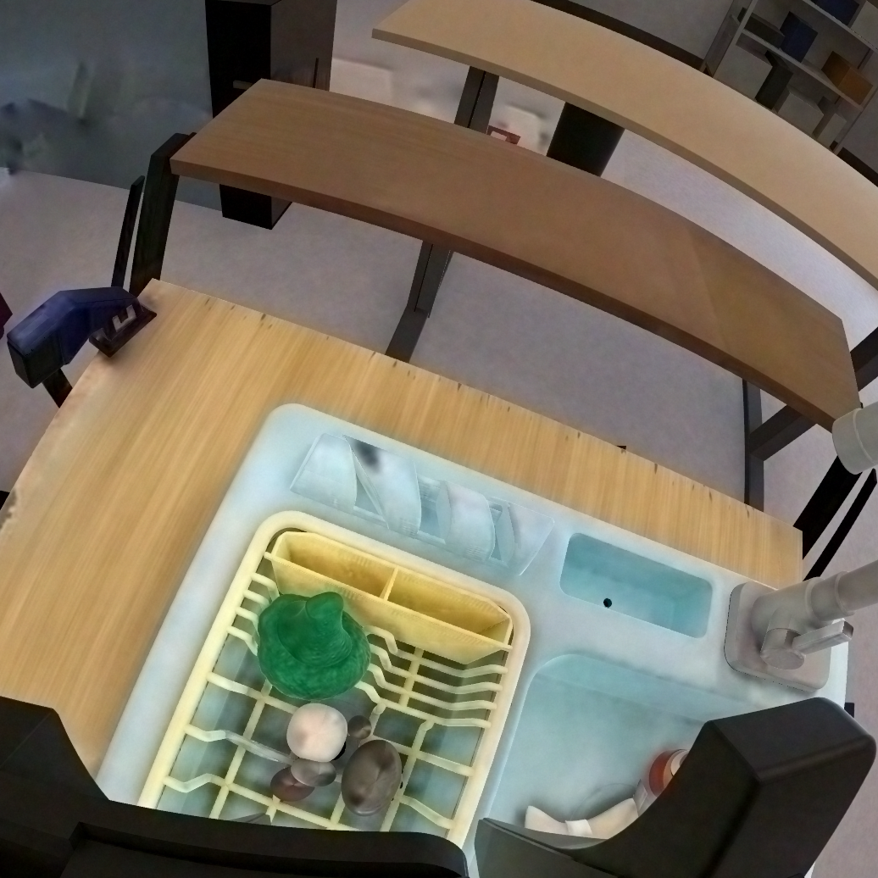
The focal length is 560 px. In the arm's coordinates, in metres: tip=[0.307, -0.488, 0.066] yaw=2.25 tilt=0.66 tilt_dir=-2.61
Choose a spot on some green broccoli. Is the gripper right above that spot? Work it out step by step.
Green broccoli: pixel (319, 667)
Where the gripper would land: (347, 783)
Error right in the image ~ -0.015 m
Error up in the image ~ 0.051 m
Image right, in the arm's axes = (cos(yaw), sin(yaw)) = (cos(2.25), sin(2.25)) = (-0.628, 0.778)
Image up, in the arm's axes = (-sin(yaw), cos(yaw)) = (-0.778, -0.628)
Move = error right * image right + error up * image up = -0.015 * (-0.628, 0.778) + 0.051 * (-0.778, -0.628) = (-0.030, -0.044) m
New position = tip + move = (0.307, -0.488) + (-0.030, -0.044) = (0.277, -0.532) m
Length of the move = sqrt((-0.030)**2 + (-0.044)**2) = 0.053 m
Lined up (within 0.02 m)? 0.053 >= 0.02, so no
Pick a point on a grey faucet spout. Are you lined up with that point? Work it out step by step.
Grey faucet spout: pixel (802, 625)
Where the gripper would land: (347, 783)
Error right in the image ~ 0.217 m
Error up in the image ~ 0.059 m
Image right, in the arm's axes = (cos(yaw), sin(yaw)) = (cos(2.25), sin(2.25)) = (-0.628, 0.778)
Image up, in the arm's axes = (-sin(yaw), cos(yaw)) = (-0.778, -0.628)
Move = error right * image right + error up * image up = 0.217 * (-0.628, 0.778) + 0.059 * (-0.778, -0.628) = (-0.182, 0.132) m
New position = tip + move = (0.307, -0.488) + (-0.182, 0.132) = (0.125, -0.356) m
Length of the move = sqrt((-0.182)**2 + 0.132**2) = 0.225 m
Lined up (within 0.02 m)? 0.225 >= 0.02, so no
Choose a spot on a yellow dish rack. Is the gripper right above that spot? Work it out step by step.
Yellow dish rack: pixel (458, 632)
Where the gripper would land: (347, 783)
Error right in the image ~ 0.045 m
Error up in the image ~ 0.069 m
Image right, in the arm's axes = (cos(yaw), sin(yaw)) = (cos(2.25), sin(2.25)) = (-0.628, 0.778)
Image up, in the arm's axes = (-sin(yaw), cos(yaw)) = (-0.778, -0.628)
Move = error right * image right + error up * image up = 0.045 * (-0.628, 0.778) + 0.069 * (-0.778, -0.628) = (-0.082, -0.008) m
New position = tip + move = (0.307, -0.488) + (-0.082, -0.008) = (0.225, -0.496) m
Length of the move = sqrt((-0.082)**2 + (-0.008)**2) = 0.082 m
Lined up (within 0.02 m)? 0.082 >= 0.02, so no
